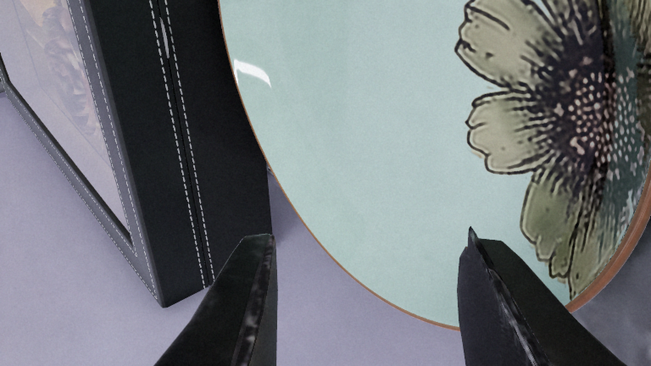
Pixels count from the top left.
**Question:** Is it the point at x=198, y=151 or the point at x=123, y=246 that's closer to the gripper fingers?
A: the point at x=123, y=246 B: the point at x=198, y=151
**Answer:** B

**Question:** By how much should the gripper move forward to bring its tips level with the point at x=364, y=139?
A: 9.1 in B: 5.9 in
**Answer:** B

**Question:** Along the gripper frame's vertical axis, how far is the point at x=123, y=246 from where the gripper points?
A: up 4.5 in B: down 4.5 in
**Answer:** B

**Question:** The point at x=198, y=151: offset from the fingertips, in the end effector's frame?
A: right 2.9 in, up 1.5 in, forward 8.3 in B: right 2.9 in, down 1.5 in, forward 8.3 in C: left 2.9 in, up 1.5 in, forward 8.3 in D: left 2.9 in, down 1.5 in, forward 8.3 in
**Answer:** D

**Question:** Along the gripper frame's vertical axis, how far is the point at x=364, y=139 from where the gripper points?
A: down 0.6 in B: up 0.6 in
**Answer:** A

